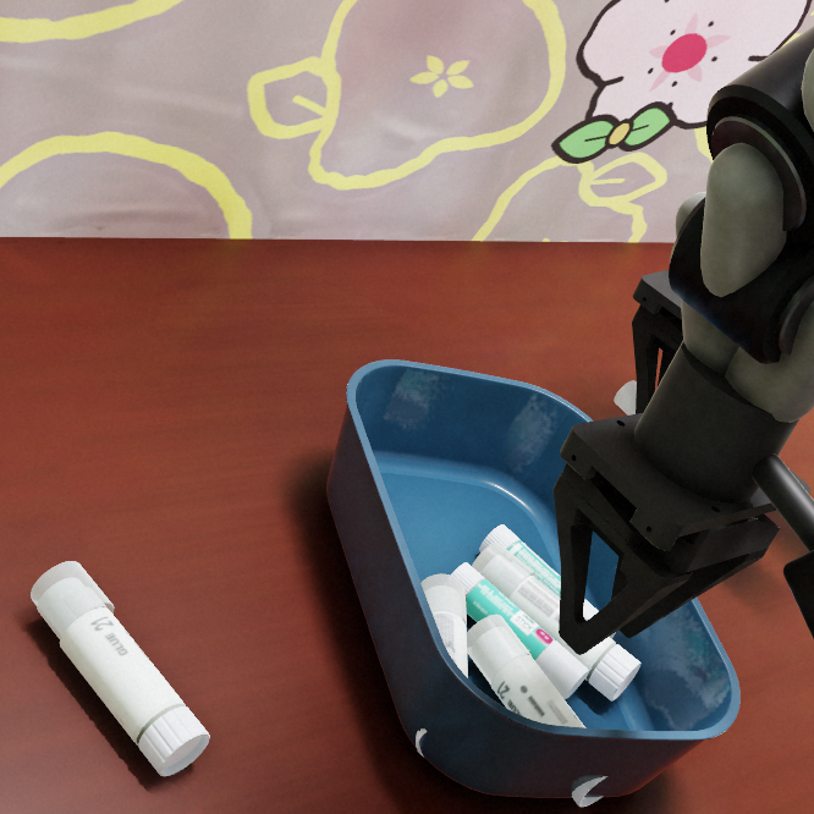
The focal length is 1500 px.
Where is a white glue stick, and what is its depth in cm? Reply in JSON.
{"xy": [183, 742], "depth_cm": 57.8}
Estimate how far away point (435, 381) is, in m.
0.799
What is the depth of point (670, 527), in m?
0.579
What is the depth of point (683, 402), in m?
0.598
